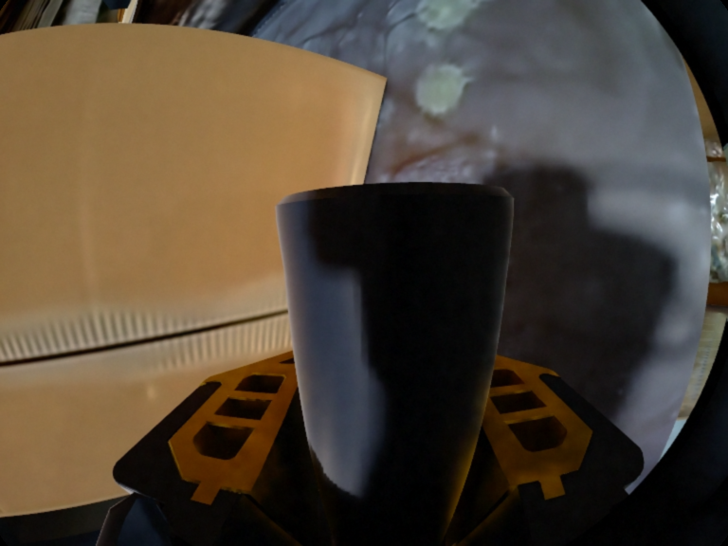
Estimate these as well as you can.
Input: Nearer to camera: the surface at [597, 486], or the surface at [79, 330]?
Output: the surface at [597, 486]
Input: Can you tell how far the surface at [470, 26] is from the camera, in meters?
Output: about 0.132 meters
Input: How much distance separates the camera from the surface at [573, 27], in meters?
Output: about 0.093 meters
